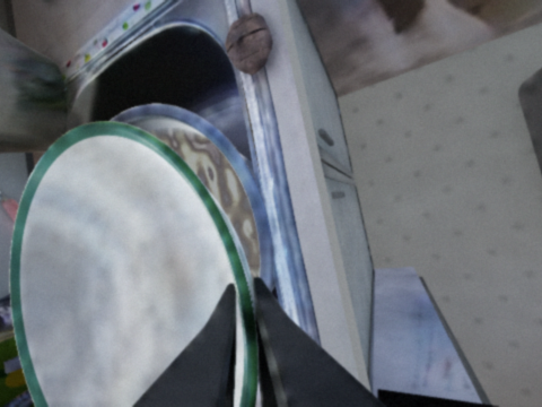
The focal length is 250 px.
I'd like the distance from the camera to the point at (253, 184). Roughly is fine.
Roughly 10 inches.
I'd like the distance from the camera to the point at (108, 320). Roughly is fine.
Roughly 7 inches.
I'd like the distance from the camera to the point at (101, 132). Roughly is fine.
Roughly 4 inches.
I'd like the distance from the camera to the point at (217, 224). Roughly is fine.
Roughly 3 inches.
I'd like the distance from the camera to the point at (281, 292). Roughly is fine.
Roughly 10 inches.
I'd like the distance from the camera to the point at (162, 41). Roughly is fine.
Roughly 12 inches.
